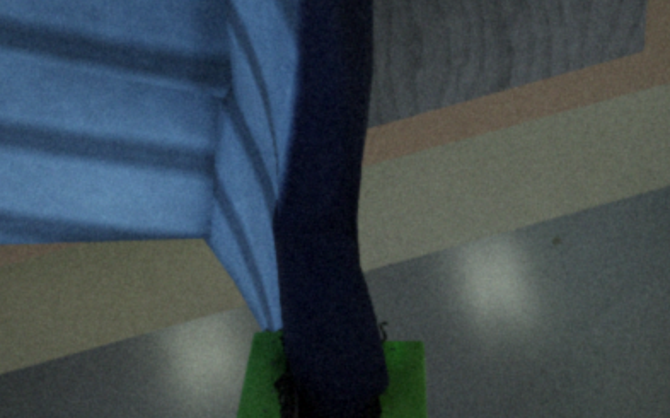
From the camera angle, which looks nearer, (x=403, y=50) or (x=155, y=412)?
(x=403, y=50)

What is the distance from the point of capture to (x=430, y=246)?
5.934ft

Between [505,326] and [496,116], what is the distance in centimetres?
167.3

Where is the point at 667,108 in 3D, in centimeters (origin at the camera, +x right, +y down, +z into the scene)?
(54.4, -16.5, 170.8)

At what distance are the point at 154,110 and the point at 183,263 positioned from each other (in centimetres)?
150.7

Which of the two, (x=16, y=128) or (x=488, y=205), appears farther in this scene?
(x=488, y=205)

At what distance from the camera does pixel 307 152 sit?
14.2 centimetres

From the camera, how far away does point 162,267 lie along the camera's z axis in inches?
66.71

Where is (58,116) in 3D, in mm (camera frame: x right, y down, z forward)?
(-55, -18, 213)

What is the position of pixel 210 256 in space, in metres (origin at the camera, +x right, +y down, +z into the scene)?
(-0.200, 0.077, 1.703)

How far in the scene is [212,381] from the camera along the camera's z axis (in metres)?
1.927

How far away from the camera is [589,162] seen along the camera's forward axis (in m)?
1.755

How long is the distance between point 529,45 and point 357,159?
0.125 meters

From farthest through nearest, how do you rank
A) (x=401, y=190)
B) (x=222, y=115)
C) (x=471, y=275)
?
(x=471, y=275)
(x=401, y=190)
(x=222, y=115)

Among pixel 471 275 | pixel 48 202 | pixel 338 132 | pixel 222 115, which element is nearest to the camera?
pixel 338 132

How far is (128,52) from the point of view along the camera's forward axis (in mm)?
197

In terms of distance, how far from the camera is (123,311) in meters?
1.745

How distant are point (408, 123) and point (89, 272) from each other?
135.4cm

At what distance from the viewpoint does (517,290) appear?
6.401 feet

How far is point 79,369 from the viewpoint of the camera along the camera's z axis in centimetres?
181.9

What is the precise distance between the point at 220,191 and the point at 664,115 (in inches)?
63.27

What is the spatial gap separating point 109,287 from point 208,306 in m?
0.174

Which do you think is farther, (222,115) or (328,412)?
(222,115)
